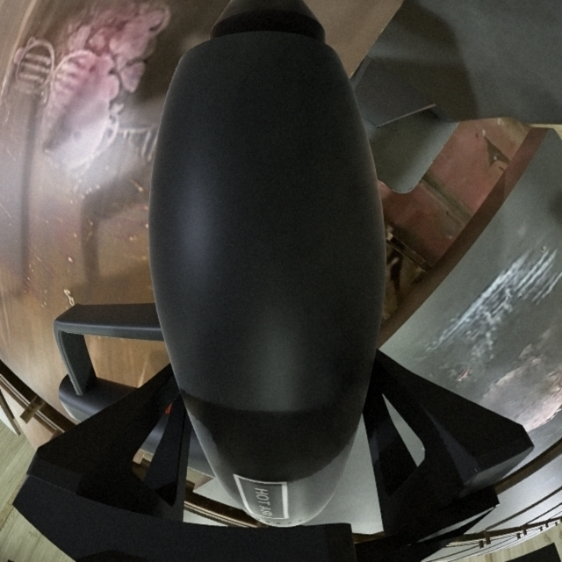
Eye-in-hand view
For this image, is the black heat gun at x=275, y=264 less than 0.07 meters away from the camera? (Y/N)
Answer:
Y
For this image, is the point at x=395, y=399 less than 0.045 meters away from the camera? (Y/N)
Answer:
N
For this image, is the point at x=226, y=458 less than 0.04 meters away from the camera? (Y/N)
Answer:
N
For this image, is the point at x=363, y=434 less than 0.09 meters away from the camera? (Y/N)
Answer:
N
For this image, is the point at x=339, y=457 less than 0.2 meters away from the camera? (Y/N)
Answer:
Y
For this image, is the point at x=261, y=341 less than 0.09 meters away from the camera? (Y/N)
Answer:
Y
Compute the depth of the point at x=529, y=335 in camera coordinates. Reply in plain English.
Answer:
Approximately 0.154 meters.
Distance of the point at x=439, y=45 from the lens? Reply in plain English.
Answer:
I'd estimate 0.136 meters.
